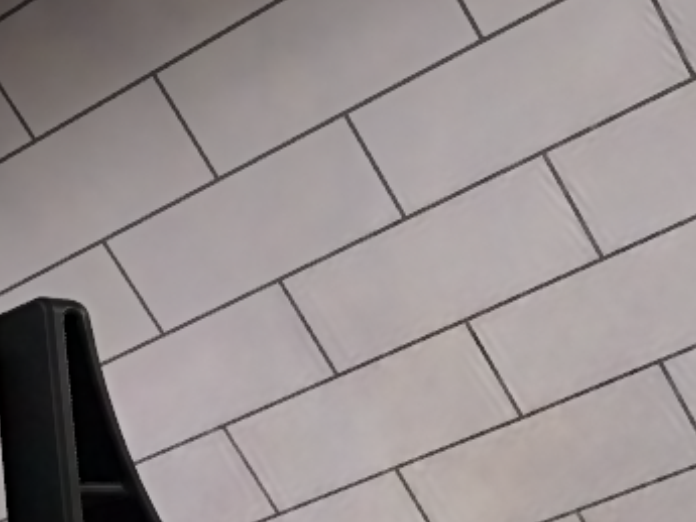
### What distance separates the point at [103, 132] from the point at [313, 347]? Answer in m.
0.096 meters

### How far are the point at [327, 138] and the point at [230, 186] from each other? Answer in m.
0.038 meters

### Now find how far the point at [299, 343] is from the point at [511, 136]. Answer in m.
0.103 meters

### How far away from the viewer does the point at [230, 186] sit? Answer in m.
0.495 meters

### I want to know how far the point at [103, 132] is from the camera. Answer in m.
0.502 meters

### What is the depth value of the point at [192, 351]? Answer in m.
0.524 meters

### The point at [327, 138] is how far from the camera? Answer in m.
0.478 meters

